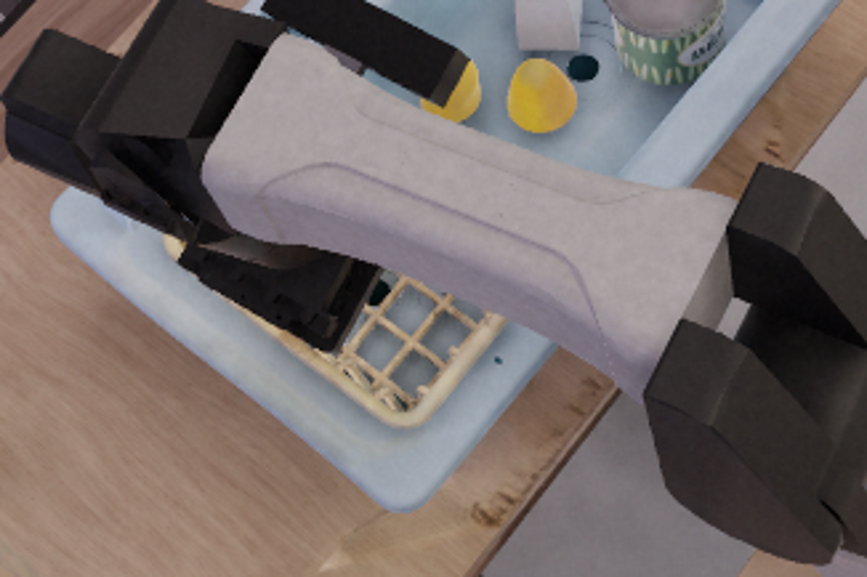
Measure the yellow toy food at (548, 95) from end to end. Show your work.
Physical span ~ 3.9 cm
Edge pixels: (507, 95), (576, 95)
Span in the image = 576 - 507 = 69 px
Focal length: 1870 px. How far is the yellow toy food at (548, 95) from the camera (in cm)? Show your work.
Distance from the camera = focal length * physical span / span in the image = 1870 * 3.9 / 69 = 105.7 cm
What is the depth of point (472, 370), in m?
0.940
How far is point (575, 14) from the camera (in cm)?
105.2
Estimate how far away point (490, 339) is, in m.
0.939
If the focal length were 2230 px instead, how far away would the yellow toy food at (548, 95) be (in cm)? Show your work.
Distance from the camera = focal length * physical span / span in the image = 2230 * 3.9 / 69 = 126.0 cm
